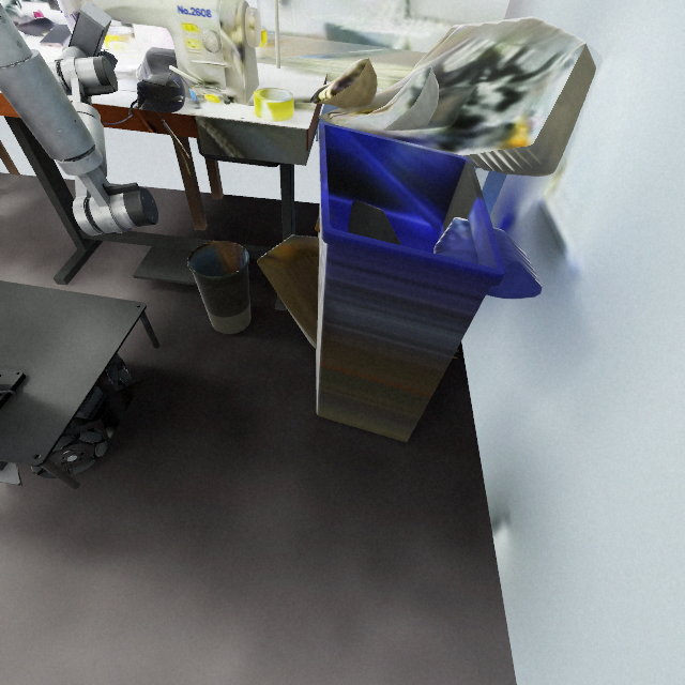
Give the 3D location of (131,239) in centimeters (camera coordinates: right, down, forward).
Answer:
(-92.0, -44.9, 164.9)

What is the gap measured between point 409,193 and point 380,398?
60.1 centimetres

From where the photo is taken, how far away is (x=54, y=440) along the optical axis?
840 millimetres

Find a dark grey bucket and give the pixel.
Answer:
[212,265]

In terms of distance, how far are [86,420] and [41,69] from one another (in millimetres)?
886

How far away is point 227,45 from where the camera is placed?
1003 mm

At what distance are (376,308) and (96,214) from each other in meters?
0.547

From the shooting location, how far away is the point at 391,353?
95.2cm

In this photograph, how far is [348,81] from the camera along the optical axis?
3.535ft

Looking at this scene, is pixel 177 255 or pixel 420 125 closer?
pixel 420 125

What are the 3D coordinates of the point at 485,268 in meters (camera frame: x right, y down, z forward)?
(0.262, -0.136, 0.695)

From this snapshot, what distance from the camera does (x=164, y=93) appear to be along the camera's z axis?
38.55 inches

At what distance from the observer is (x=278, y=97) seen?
106.4 cm

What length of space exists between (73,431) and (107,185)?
2.350 feet

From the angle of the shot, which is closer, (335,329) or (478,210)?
(478,210)

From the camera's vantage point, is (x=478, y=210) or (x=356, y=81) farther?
(x=356, y=81)

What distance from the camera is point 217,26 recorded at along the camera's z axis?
0.987m

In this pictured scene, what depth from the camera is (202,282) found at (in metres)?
1.287
